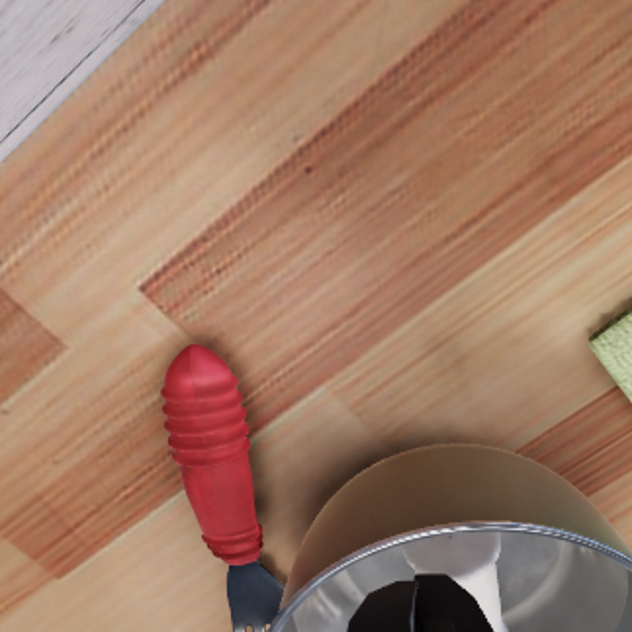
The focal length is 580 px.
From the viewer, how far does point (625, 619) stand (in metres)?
0.195

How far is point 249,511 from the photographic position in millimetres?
198

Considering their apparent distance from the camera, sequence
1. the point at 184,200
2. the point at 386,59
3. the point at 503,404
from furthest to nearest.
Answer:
1. the point at 503,404
2. the point at 184,200
3. the point at 386,59

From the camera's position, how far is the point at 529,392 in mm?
184

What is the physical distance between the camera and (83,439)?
0.670ft

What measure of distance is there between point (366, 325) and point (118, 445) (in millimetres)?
92

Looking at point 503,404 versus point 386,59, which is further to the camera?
point 503,404

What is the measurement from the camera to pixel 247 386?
190 mm

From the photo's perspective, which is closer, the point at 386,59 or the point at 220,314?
the point at 386,59

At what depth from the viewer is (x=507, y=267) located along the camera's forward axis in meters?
0.165

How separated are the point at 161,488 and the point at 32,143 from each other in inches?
4.70

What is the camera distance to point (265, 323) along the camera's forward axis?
0.589 ft

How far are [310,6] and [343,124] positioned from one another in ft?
0.101

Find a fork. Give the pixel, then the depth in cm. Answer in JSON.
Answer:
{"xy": [222, 497], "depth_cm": 19.2}

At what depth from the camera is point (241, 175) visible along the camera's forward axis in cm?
15.8

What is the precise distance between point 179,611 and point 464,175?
0.190 meters

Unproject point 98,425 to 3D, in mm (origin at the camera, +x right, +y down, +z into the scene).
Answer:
(-69, 33, 201)

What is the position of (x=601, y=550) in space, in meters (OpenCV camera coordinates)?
(0.070, 0.055, 0.146)
